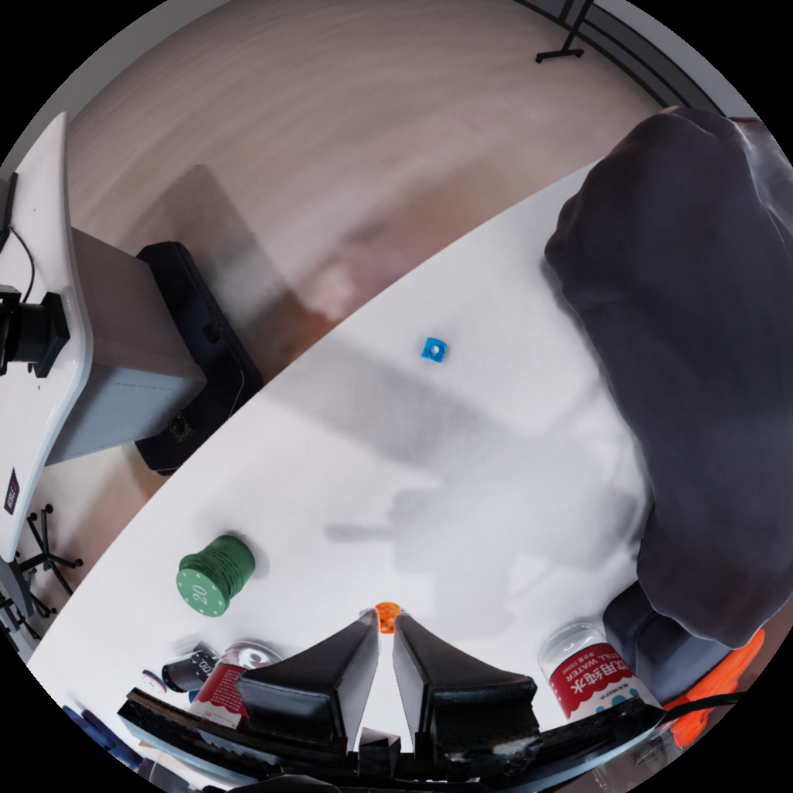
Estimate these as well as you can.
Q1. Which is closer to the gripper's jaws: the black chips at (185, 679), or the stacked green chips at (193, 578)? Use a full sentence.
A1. Weighing the black chips at (185, 679) against the stacked green chips at (193, 578), the one closer to the hand is the stacked green chips.

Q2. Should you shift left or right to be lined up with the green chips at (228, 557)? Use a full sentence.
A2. To reach the green chips at (228, 557), the hand has to go left.

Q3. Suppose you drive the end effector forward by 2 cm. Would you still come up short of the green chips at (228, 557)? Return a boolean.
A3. True

